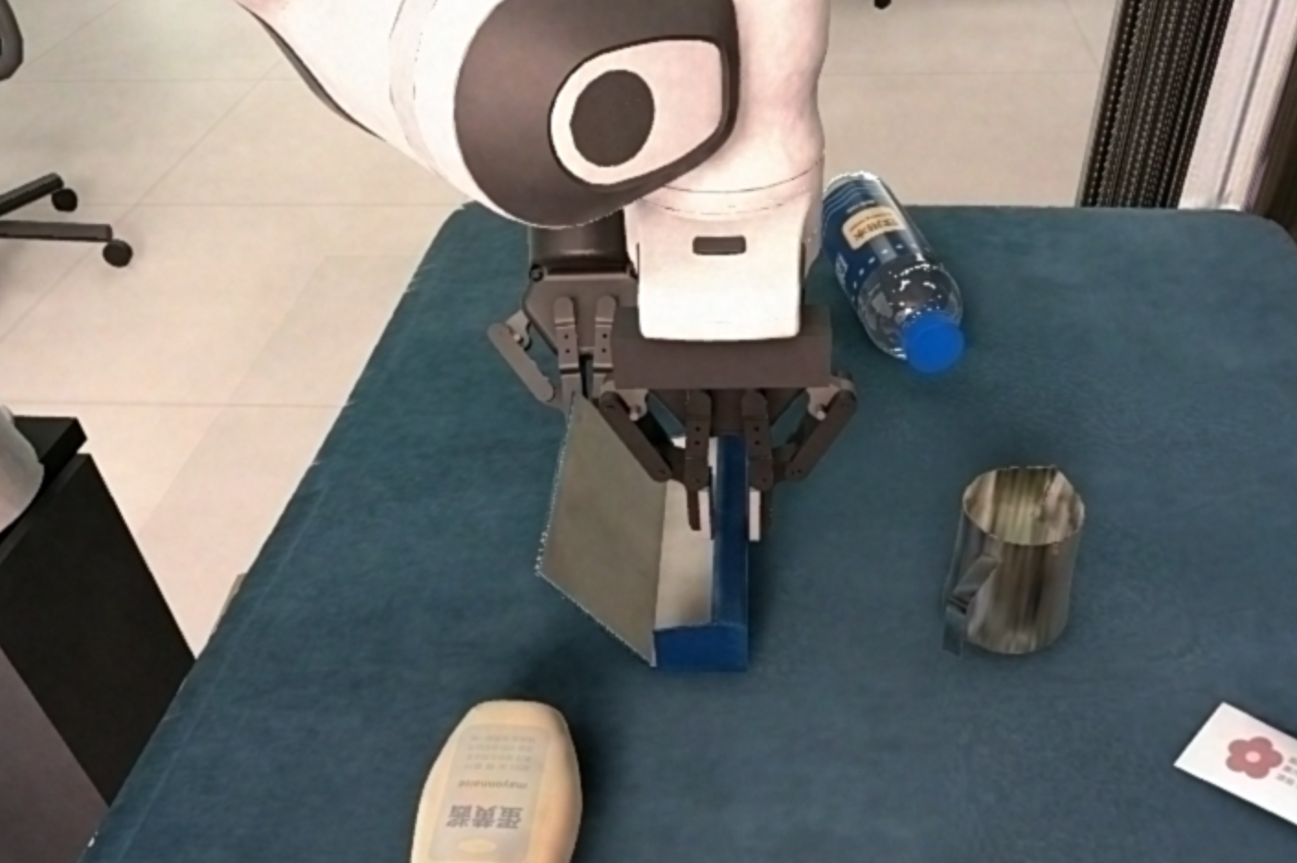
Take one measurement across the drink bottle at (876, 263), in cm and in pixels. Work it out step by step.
Real size ≈ 6.6 cm
Edge pixels: (842, 286), (922, 235)
Size in pixels = √((922 - 842)² + (286 - 235)²) = 95 px
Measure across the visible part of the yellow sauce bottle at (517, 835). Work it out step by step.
Real size ≈ 7.0 cm
Edge pixels: (417, 815), (574, 847)
Size in pixels = √((574 - 417)² + (847 - 815)²) = 160 px
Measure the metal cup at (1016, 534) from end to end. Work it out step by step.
Real size ≈ 9.9 cm
Edge pixels: (996, 651), (1029, 466)
Size in pixels = √((1029 - 996)² + (651 - 466)²) = 188 px
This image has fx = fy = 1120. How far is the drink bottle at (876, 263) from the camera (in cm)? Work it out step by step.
Distance from the camera = focal length · real size / size in pixels = 1120 · 6.6 / 95 = 77.8 cm
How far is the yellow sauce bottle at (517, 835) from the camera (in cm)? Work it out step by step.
Distance from the camera = focal length · real size / size in pixels = 1120 · 7.0 / 160 = 49.0 cm
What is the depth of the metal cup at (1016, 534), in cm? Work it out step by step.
Distance from the camera = focal length · real size / size in pixels = 1120 · 9.9 / 188 = 59.0 cm
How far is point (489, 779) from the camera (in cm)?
49.3
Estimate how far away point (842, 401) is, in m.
0.553
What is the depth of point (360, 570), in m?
0.662
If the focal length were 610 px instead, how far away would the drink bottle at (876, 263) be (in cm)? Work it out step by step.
Distance from the camera = focal length · real size / size in pixels = 610 · 6.6 / 95 = 42.4 cm
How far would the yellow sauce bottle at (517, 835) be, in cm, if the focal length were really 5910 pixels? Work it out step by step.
Distance from the camera = focal length · real size / size in pixels = 5910 · 7.0 / 160 = 258.6 cm
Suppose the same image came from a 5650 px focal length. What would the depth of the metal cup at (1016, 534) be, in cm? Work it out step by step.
Distance from the camera = focal length · real size / size in pixels = 5650 · 9.9 / 188 = 297.5 cm
